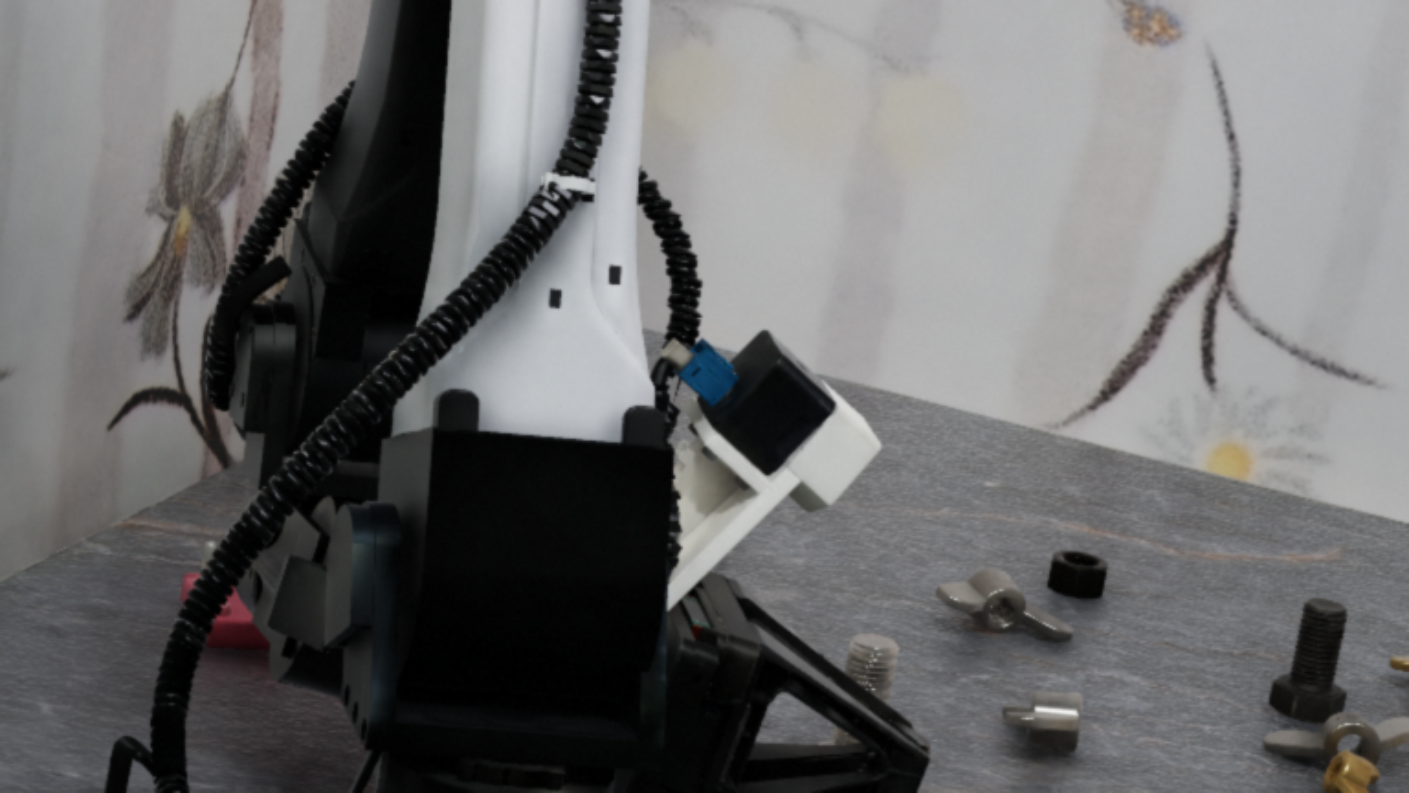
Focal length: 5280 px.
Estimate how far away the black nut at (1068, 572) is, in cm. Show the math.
Real span ≈ 2.1 cm
Endpoints: (1049, 569), (1104, 580)
Apparent span = √((1104 − 1049)² + (580 − 569)²) = 56 px
Distance from the camera = focal length × real span / apparent span = 5280 × 2.1 / 56 = 198.0 cm
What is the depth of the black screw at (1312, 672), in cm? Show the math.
Real span ≈ 4.4 cm
Endpoints: (1303, 721), (1327, 598)
Apparent span = √((1327 − 1303)² + (721 − 598)²) = 125 px
Distance from the camera = focal length × real span / apparent span = 5280 × 4.4 / 125 = 185.9 cm
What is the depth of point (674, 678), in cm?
158.0
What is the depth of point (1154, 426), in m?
2.20
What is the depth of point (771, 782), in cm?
164.1
